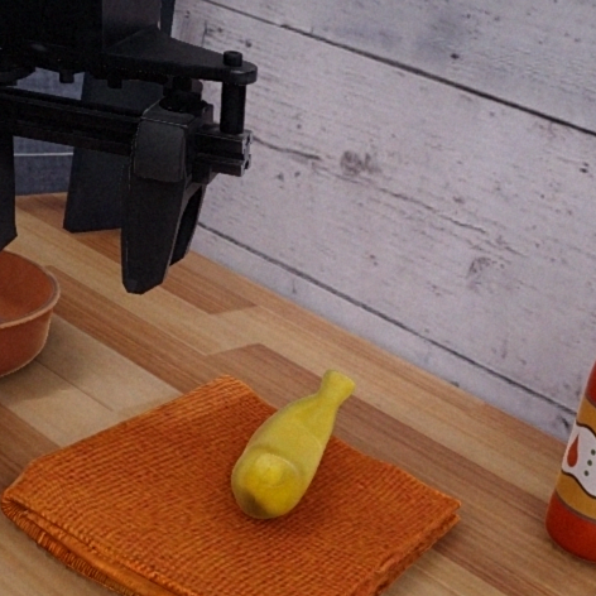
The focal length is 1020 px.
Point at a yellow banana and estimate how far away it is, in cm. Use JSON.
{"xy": [262, 493], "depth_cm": 28.2}
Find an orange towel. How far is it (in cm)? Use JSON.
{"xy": [298, 582], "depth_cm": 27.0}
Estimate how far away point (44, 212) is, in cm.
52.1
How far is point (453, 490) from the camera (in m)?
0.36
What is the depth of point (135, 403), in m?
0.36
